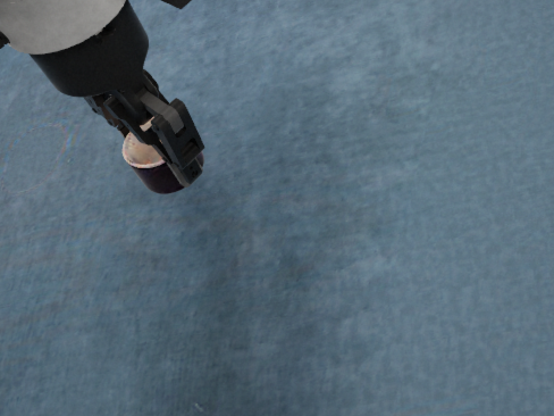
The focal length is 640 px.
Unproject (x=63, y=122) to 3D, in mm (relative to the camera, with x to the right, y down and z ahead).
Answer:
(-239, -96, 719)

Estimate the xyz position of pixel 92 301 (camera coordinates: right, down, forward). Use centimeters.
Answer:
(-16.0, 8.1, 56.7)

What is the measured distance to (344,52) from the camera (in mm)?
641

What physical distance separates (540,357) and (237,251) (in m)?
0.25

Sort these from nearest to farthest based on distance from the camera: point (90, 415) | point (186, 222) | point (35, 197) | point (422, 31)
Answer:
point (90, 415) < point (186, 222) < point (422, 31) < point (35, 197)

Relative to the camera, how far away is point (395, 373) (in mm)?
448

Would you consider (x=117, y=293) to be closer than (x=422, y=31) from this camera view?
Yes

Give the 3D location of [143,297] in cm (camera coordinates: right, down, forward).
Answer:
(-11.3, 7.5, 55.2)

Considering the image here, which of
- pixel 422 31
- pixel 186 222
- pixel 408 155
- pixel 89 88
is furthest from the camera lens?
pixel 422 31

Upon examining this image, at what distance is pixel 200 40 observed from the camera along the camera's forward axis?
0.73 meters

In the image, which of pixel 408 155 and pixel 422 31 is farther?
pixel 422 31

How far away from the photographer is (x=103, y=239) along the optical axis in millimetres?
603

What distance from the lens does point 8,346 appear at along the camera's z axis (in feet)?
1.87

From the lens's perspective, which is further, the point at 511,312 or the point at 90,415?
the point at 90,415

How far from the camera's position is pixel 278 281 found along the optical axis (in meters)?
0.52

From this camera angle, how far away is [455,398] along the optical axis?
1.398ft

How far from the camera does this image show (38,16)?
14.61 inches

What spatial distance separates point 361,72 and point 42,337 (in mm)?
379

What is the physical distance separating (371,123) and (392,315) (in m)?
0.19

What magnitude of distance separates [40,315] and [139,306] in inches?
3.82

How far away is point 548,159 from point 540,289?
11.4 centimetres

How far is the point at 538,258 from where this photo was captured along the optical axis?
0.46 metres

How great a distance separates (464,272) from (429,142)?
12.8 cm
